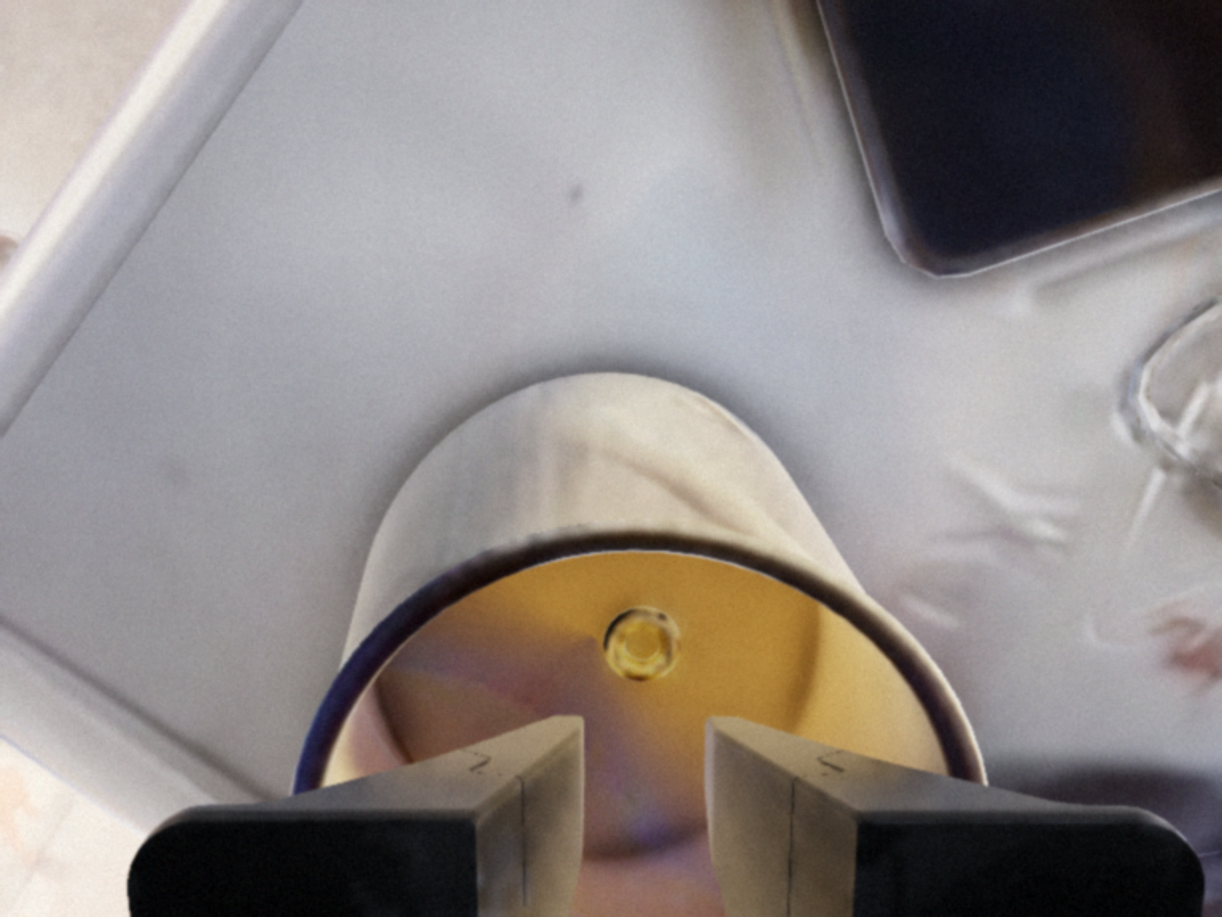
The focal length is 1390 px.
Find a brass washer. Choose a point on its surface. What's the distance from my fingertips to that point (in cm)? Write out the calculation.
Where the fingertips would meet: at (644, 742), depth ≈ 18.7 cm
Brass washer: at (619, 629), depth ≈ 22.9 cm
Ahead = object depth − fingertip depth = 22.9 − 18.7 = 4.2 cm
Right of the fingertips ≈ -0.3 cm
Down from the fingertips ≈ -1.0 cm
Total distance = √(ahead² + right² + down²) = √(4.2² + (-0.3)² + (-1.0)²) = 4.3 cm
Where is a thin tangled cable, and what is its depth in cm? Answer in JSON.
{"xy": [1205, 312], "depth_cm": 22.0}
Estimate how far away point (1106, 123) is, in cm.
20.9
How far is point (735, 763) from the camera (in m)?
0.158
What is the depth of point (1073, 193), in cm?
21.1
